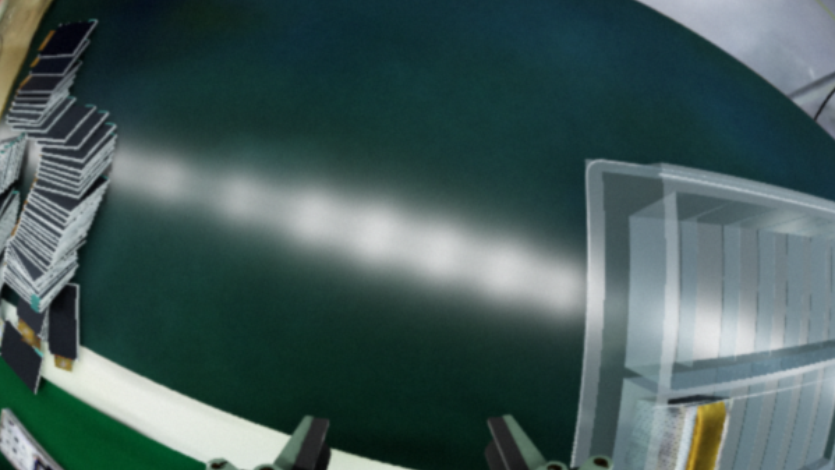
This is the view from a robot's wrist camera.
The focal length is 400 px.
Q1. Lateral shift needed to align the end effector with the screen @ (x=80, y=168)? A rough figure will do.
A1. left by 23 cm

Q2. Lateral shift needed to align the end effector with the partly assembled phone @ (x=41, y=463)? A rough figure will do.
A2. left by 34 cm

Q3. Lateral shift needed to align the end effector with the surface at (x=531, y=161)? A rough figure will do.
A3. right by 8 cm

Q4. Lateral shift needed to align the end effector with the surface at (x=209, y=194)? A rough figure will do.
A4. left by 13 cm

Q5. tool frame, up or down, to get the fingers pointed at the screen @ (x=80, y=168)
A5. up

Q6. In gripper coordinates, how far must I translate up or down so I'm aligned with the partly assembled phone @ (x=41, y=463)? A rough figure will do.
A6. down by 10 cm

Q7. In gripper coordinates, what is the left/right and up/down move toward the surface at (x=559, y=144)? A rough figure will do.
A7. right by 10 cm / up by 16 cm

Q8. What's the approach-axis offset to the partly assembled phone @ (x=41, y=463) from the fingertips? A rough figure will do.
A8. 3 cm

